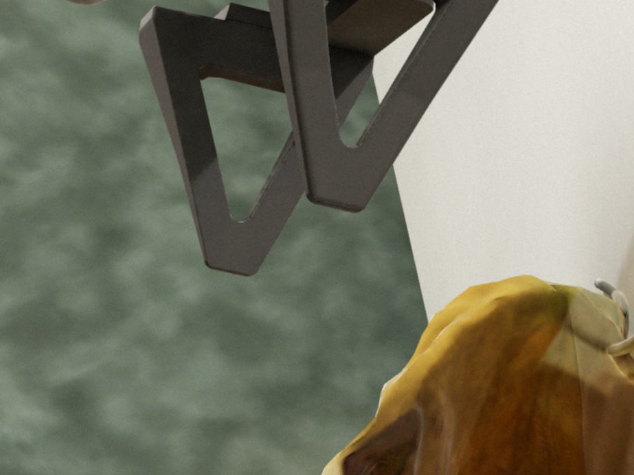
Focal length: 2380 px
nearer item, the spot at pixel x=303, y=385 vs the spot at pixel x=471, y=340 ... the spot at pixel x=471, y=340
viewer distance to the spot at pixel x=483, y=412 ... 1.80 m
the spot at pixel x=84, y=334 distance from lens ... 2.58 m
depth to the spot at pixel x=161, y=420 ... 2.50 m
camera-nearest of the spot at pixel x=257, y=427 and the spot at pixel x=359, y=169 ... the spot at pixel x=359, y=169
